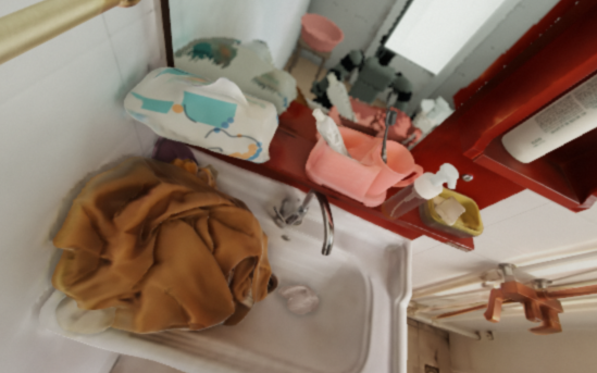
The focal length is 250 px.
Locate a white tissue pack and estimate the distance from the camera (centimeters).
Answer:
(208,123), 44.3 centimeters

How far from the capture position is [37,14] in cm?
13.2

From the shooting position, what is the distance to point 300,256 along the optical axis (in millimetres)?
804

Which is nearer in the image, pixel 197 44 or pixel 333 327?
pixel 197 44

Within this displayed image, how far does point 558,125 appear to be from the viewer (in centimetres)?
34.6

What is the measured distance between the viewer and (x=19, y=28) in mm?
126

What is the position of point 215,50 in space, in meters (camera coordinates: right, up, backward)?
(-0.152, 0.253, -0.460)

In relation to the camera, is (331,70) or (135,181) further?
(135,181)

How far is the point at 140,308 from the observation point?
46.5 cm

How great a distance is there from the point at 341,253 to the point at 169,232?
499 millimetres

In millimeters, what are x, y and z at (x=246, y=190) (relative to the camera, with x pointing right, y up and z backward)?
(-157, -11, -766)

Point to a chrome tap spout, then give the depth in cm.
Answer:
[321,197], 57.4 cm

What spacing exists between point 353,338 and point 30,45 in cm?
81.1

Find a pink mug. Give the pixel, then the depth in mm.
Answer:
(398, 166), 518 mm

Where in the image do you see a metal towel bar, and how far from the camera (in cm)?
(14,34), 12.5 cm

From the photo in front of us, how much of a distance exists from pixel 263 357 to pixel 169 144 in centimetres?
56.2

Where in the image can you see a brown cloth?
[161, 241]

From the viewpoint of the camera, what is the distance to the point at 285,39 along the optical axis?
0.408 meters

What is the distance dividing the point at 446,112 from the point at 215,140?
41.3 centimetres

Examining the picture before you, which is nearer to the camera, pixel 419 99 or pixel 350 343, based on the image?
pixel 419 99

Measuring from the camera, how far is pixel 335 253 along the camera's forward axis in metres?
0.789

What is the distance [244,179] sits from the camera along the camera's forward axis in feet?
2.462
